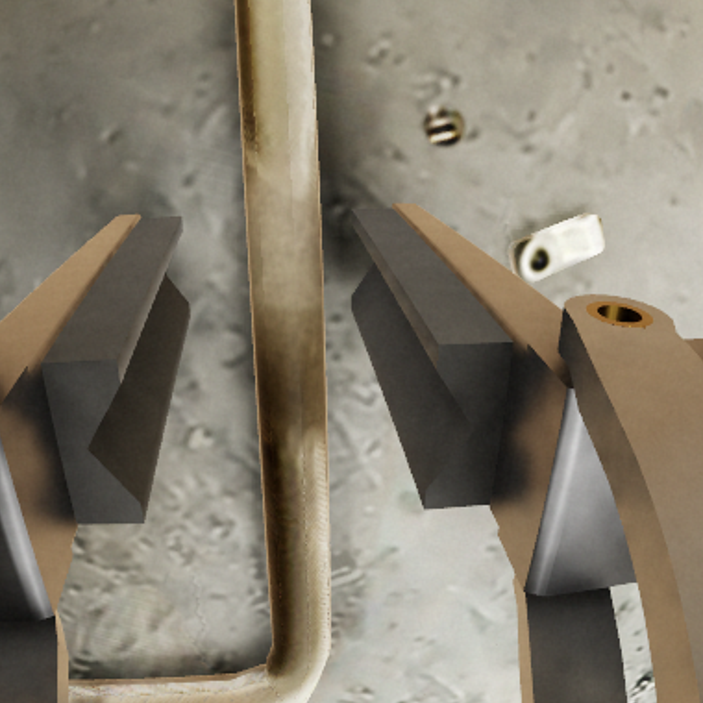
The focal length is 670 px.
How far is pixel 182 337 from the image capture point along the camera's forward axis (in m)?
0.108

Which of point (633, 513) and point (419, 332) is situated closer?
point (633, 513)

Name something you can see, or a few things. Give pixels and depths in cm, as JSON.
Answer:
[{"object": "small silver metal bracket", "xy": [568, 250], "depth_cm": 13.2}]

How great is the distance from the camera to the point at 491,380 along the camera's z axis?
65mm

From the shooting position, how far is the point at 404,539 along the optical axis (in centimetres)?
14.8

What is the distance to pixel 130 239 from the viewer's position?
0.100 meters

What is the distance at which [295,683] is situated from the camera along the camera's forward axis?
13.9cm

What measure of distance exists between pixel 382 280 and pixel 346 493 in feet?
0.170

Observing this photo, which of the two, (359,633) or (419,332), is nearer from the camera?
(419,332)

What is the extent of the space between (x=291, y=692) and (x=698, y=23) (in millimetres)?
178

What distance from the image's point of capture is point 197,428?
135mm

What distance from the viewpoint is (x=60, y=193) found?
4.71 inches

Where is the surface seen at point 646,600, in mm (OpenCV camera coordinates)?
(14, 12, 29)

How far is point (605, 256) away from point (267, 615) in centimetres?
11.1

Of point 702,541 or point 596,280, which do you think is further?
point 596,280

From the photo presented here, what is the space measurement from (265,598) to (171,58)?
118 mm

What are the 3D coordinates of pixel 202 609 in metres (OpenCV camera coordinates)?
(-0.034, 0.060, 0.146)

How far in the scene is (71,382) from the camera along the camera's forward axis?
59mm
